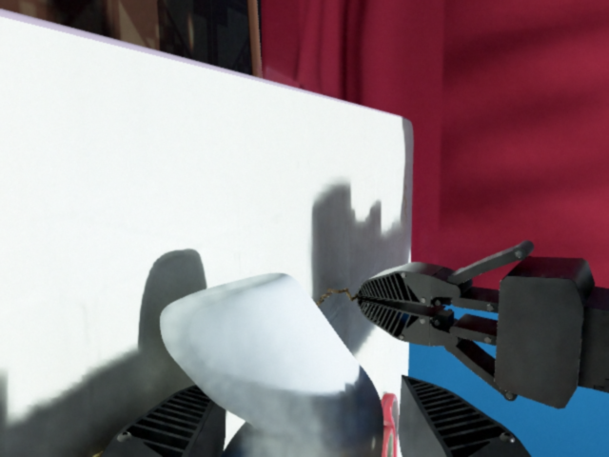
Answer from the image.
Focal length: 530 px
3D distance between the white cushion at (285,386) and point (434,380) = 184 centimetres.
distant one of point (423,110), the white cushion at (285,386) = Point (423,110).
point (363,399) distance from lens = 17 centimetres.
depth to point (602,380) = 30 centimetres.
depth reading for point (526,151) = 95 centimetres.
est. distance point (526,151) to point (385,397) = 58 centimetres.
point (385,397) vs point (434,380) closest = Point (385,397).
depth reading for point (422,343) = 37 centimetres.
